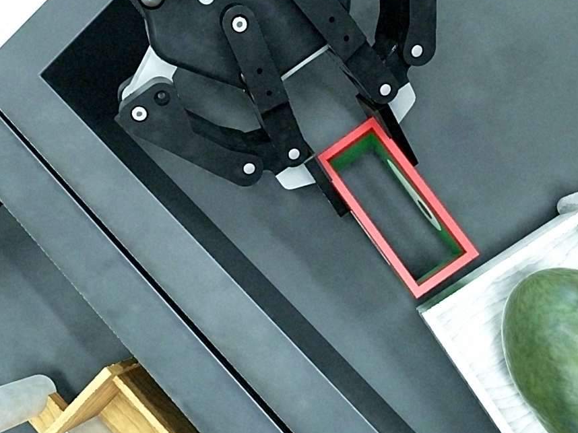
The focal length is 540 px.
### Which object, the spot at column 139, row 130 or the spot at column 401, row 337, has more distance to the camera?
the spot at column 401, row 337

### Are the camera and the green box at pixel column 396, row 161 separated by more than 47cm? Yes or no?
no

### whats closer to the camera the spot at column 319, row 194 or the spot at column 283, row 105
the spot at column 283, row 105

